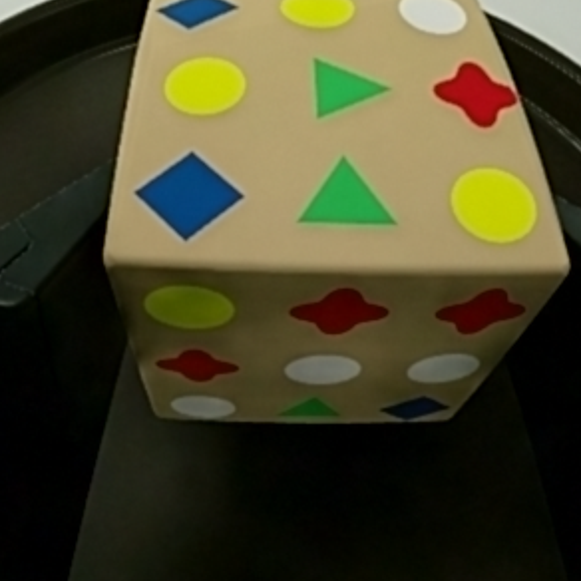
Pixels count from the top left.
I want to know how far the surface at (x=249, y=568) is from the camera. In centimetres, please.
Close to 13.0 centimetres.

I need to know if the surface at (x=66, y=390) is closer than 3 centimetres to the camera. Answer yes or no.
No

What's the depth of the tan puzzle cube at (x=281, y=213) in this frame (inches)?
It's 2.9 inches away.

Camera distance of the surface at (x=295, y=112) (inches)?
Approximately 3.2 inches.

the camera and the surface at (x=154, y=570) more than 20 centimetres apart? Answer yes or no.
No

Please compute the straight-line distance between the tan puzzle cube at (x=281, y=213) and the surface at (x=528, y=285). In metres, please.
Best guess: 0.031 metres.

